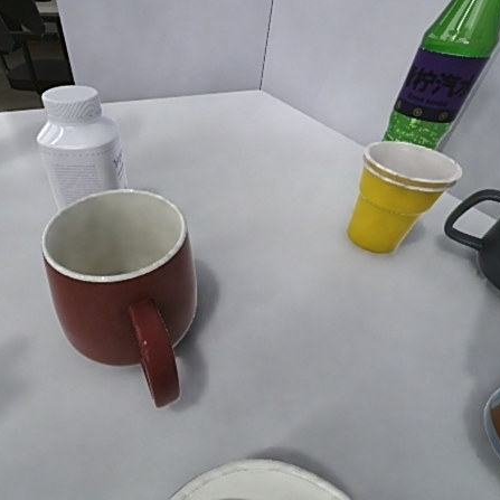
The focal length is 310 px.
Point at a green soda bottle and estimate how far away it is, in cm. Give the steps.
Pixel: (462, 31)
Opposite edges: (421, 37), (483, 71)
Span in pixels = √((483 - 421)² + (71 - 37)²) = 71 px
Physical span ≈ 6.3 cm
Depth = focal length × physical span / span in pixels = 310 × 6.3 / 71 = 27.5 cm
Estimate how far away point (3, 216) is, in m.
0.32
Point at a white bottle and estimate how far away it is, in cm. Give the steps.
Pixel: (69, 163)
Opposite edges: (41, 154), (118, 130)
Span in pixels = √((118 - 41)² + (154 - 130)²) = 81 px
Physical span ≈ 6.3 cm
Depth = focal length × physical span / span in pixels = 310 × 6.3 / 81 = 24.1 cm
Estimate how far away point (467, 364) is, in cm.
21.6
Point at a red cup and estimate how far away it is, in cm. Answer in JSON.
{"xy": [124, 269], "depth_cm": 25.4}
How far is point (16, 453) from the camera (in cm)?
16.5
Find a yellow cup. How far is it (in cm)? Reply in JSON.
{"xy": [428, 173], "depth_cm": 28.0}
